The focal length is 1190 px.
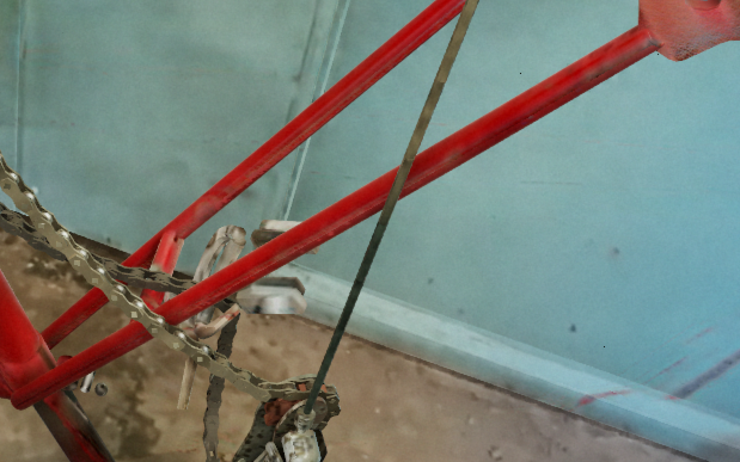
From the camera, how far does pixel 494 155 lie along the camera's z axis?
927 mm

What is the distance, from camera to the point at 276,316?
1076 millimetres

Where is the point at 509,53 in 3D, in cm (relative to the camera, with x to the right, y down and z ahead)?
(9.8, -12.7, 85.6)

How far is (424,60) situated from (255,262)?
15.65 inches

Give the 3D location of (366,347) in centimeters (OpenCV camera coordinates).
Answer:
(-0.4, 10.4, 107.8)

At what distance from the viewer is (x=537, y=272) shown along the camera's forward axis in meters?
1.007

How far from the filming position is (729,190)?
90.1cm

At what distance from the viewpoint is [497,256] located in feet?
3.292

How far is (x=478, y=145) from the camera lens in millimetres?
427

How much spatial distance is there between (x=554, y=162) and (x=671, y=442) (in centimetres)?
30.2

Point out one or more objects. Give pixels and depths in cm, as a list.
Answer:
- bicycle chain (206, 356): 56.8 cm
- thin wire (447, 65): 40.4 cm

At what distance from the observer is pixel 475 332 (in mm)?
1066

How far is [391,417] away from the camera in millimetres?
1042

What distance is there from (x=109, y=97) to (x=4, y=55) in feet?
0.307

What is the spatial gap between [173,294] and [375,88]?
0.343 metres
